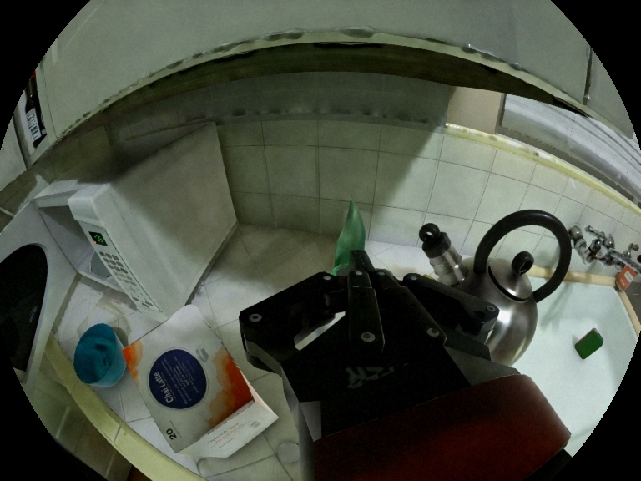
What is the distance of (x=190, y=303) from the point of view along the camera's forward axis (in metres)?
0.367

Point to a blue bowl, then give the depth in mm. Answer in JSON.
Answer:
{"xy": [104, 357], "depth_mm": 247}

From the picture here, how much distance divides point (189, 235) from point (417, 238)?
0.446 meters

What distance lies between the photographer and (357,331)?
74 mm

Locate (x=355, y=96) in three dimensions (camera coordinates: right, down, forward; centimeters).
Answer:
(5.7, -23.5, 32.1)

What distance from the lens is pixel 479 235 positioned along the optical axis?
1.372 feet

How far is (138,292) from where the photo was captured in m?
0.252

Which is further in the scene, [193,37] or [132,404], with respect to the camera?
[132,404]

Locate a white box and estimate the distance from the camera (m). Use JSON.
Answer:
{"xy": [213, 390], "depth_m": 0.170}

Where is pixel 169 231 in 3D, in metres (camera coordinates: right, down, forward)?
(-0.224, -0.013, 0.288)

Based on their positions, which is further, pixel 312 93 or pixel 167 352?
pixel 312 93

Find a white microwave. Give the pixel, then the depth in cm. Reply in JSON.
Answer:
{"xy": [139, 184], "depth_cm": 22.0}

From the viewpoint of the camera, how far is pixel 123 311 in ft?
1.095

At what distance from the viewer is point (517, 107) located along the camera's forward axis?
0.247 m

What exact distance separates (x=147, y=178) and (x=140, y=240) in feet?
0.264

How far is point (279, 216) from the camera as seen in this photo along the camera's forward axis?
51.7 centimetres

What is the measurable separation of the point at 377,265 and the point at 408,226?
105 mm

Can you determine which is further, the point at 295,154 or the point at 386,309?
the point at 295,154

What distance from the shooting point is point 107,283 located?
33.6 centimetres

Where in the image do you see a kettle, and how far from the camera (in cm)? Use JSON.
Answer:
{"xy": [514, 285], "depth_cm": 20.0}

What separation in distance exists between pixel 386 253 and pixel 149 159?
0.453 m
